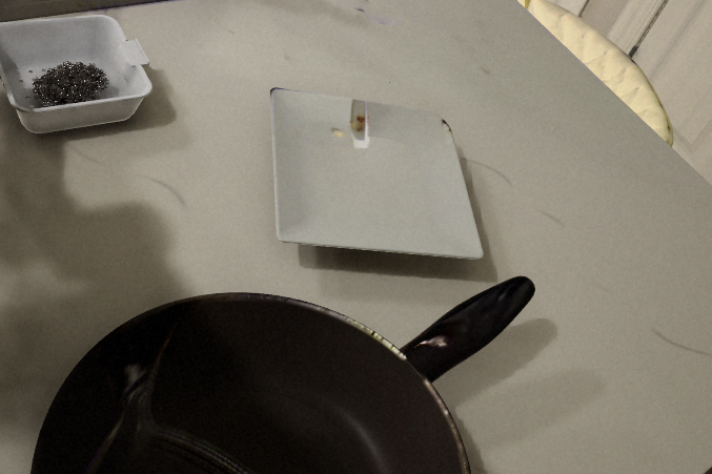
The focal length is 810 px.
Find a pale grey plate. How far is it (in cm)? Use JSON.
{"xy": [377, 170], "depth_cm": 80.6}
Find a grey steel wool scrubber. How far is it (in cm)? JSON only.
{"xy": [51, 84], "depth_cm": 76.0}
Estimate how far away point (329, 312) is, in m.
0.645
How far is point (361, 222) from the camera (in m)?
0.752
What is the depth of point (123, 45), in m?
0.801
